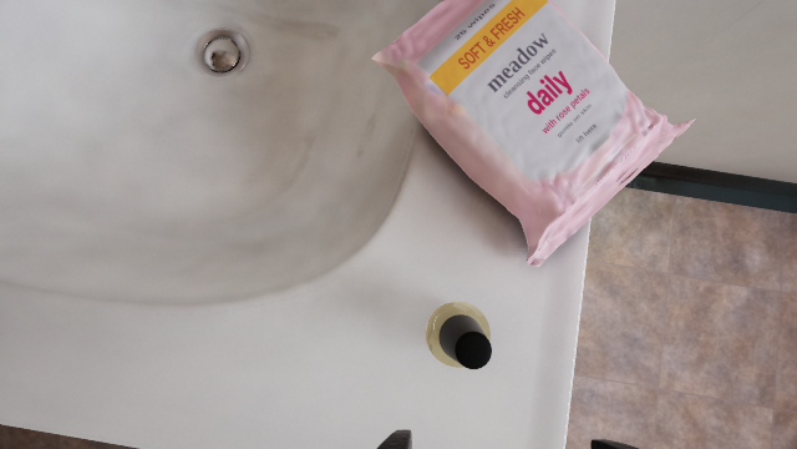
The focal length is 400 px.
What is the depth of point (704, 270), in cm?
106.5
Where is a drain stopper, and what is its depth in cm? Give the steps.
Pixel: (226, 51)
Opposite edges: (203, 54), (240, 54)
Span in pixels = 240 - 203 = 37 px
Actual span ≈ 3.6 cm
Depth = focal length × actual span / span in pixels = 400 × 3.6 / 37 = 38.9 cm
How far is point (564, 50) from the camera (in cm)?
20.8
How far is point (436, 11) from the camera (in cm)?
22.9
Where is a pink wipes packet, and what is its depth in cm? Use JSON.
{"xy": [516, 132], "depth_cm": 20.3}
